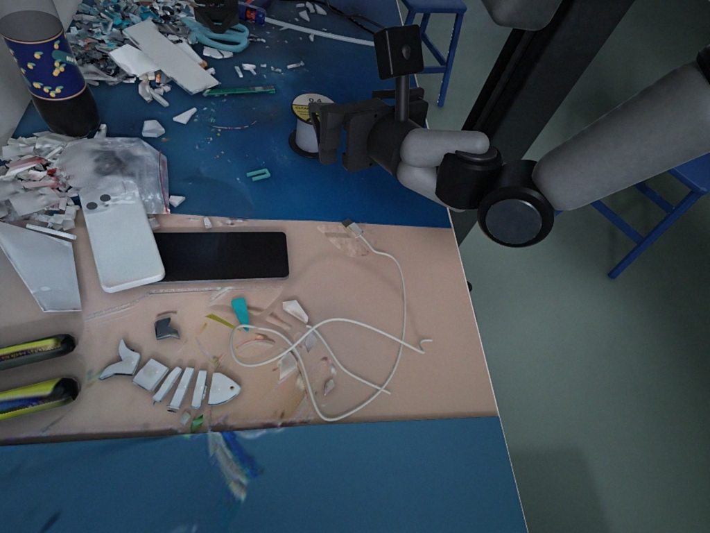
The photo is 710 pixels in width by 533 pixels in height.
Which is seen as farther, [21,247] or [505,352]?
[505,352]

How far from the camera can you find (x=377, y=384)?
1.455 feet

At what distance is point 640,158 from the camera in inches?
11.09

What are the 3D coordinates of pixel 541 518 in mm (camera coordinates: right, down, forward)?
(508, 688, 1105)

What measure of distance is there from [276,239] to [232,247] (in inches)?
2.15

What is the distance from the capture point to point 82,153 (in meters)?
0.50

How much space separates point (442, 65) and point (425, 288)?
5.507 ft

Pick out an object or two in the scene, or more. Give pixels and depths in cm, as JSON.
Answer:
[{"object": "blue stool", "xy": [695, 178], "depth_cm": 132.8}, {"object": "plastic bottle", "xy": [62, 97], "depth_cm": 48.5}, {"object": "yellow black tool handle", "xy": [19, 359], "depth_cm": 37.2}, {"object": "black phone", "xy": [175, 255], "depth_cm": 46.9}, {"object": "clear plastic bag", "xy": [82, 166], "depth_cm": 49.1}, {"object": "white phone", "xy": [125, 237], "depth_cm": 45.4}]

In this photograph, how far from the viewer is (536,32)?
26.40 inches

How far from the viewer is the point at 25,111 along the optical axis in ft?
1.79

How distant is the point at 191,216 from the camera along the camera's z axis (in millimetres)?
512

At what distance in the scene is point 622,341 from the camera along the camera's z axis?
147.9 centimetres

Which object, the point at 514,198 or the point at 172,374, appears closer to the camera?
the point at 514,198

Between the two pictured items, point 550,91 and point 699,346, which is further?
point 699,346

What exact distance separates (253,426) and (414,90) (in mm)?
401

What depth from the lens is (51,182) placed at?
47.9 centimetres

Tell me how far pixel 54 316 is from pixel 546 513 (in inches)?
49.50

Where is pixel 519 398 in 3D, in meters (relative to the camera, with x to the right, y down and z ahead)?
(0.521, 0.416, 1.282)
